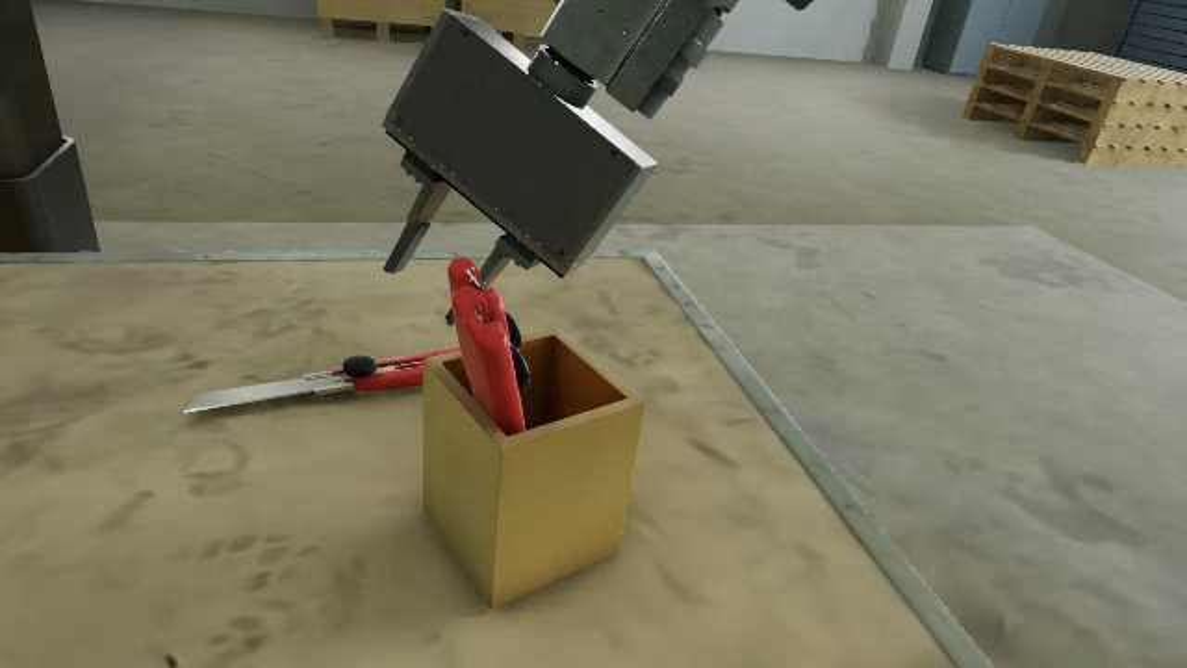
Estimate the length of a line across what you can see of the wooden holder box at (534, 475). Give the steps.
Real size: about 13.1 cm
Endpoints: (534, 332), (534, 589)
Apparent size = 589 - 332 = 257 px
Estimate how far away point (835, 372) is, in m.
2.074
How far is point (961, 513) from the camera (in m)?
1.606
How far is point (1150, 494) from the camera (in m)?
1.743
